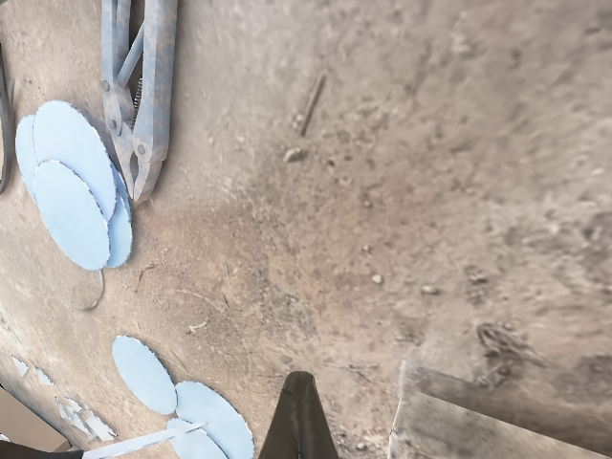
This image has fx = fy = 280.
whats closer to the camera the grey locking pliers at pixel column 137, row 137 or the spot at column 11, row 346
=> The grey locking pliers at pixel column 137, row 137
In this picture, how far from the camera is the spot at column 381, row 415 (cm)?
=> 21.2 cm
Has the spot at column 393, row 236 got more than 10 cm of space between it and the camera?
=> Yes
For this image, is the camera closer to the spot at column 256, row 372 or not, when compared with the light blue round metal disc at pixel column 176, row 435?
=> No
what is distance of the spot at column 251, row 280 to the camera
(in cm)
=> 22.5 cm
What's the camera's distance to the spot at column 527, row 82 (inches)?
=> 4.7 in
